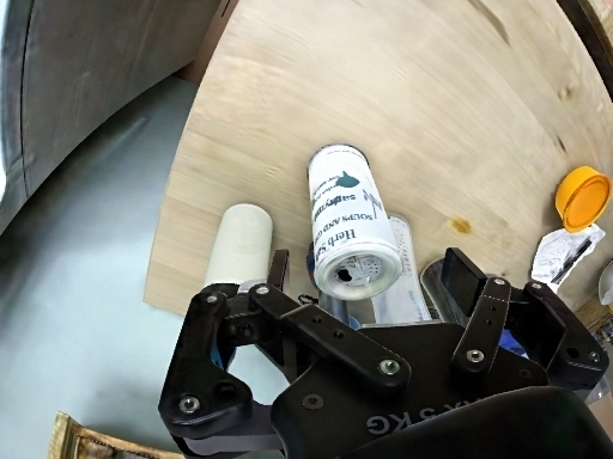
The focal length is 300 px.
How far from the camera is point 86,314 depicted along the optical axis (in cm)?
32.8

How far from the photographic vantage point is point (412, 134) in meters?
0.221

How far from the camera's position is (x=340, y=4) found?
0.510ft

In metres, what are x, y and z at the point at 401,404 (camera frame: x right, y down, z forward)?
(0.024, 0.044, 0.064)

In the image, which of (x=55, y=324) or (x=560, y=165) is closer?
(x=560, y=165)

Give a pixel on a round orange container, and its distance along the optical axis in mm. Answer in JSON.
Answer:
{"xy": [590, 202], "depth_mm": 229}

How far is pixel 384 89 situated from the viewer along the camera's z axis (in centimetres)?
19.6

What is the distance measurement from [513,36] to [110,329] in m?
0.539

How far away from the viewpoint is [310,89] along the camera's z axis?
197mm

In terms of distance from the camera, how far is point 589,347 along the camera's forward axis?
0.065 meters

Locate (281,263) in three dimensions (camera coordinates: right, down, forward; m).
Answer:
(-0.011, 0.015, 0.135)

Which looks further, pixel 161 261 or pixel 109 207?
pixel 109 207

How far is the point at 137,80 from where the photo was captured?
0.523 metres

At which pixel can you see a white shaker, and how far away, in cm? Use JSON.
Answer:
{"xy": [340, 245], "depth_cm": 14.9}

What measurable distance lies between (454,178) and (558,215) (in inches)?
7.26

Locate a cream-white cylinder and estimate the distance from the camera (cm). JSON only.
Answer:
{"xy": [253, 239], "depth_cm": 23.1}

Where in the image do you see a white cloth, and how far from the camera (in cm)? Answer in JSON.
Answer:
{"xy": [560, 245], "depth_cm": 31.9}

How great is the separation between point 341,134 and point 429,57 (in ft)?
0.292

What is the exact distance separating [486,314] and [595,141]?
1.023 feet

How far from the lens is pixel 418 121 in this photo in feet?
0.700

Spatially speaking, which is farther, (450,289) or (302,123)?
(302,123)
